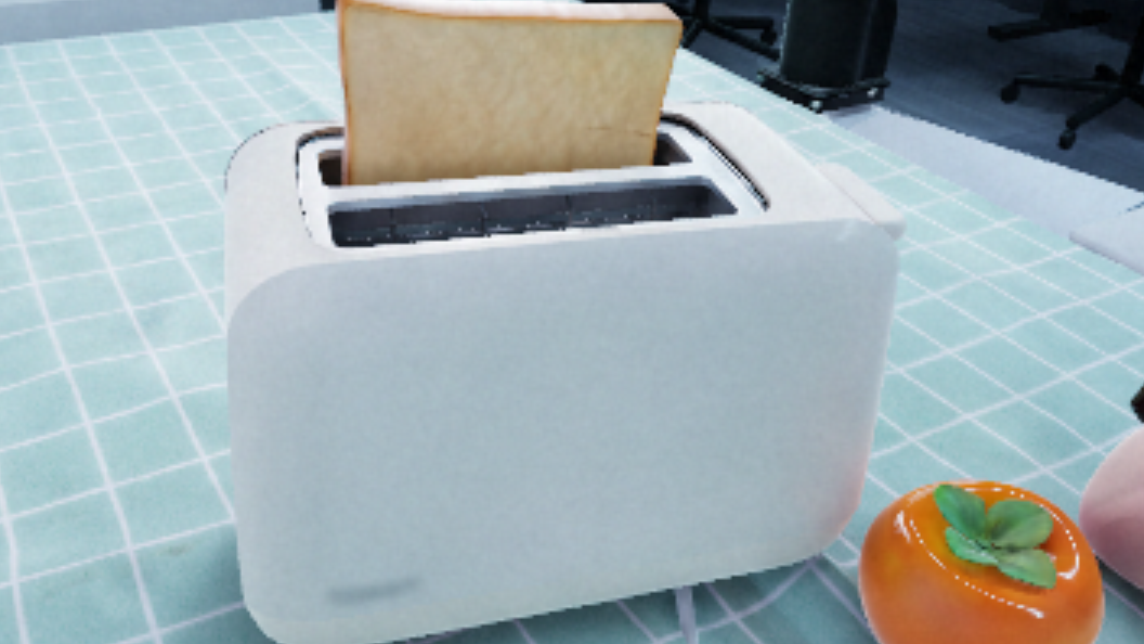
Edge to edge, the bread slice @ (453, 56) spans 2.3in.
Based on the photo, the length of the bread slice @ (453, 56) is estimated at 4.3in.
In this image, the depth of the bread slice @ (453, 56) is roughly 12.9in.
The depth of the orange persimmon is 13.3in.
